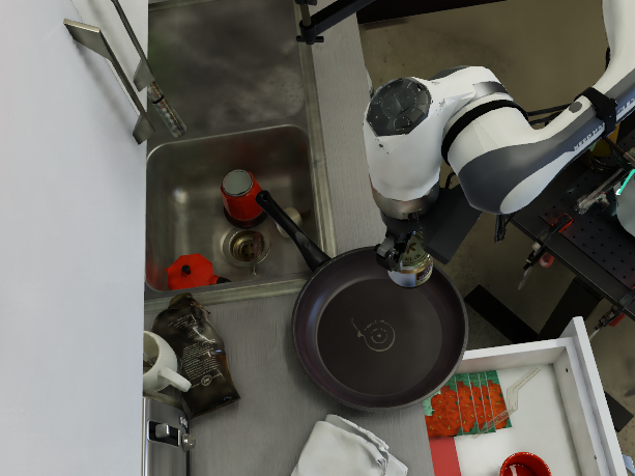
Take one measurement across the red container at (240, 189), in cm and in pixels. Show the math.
Physical span ~ 14.1 cm
Endpoints: (236, 169), (249, 227)
Apparent span = sqrt((249 - 236)**2 + (227 - 169)**2) = 59 px
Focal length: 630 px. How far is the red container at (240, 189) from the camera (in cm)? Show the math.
Distance from the camera = focal length * physical span / apparent span = 630 * 14.1 / 59 = 150.6 cm
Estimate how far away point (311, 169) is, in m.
1.341
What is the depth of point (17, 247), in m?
0.450
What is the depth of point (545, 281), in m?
2.179
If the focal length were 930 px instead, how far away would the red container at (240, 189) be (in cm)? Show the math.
Distance from the camera = focal length * physical span / apparent span = 930 * 14.1 / 59 = 222.3 cm
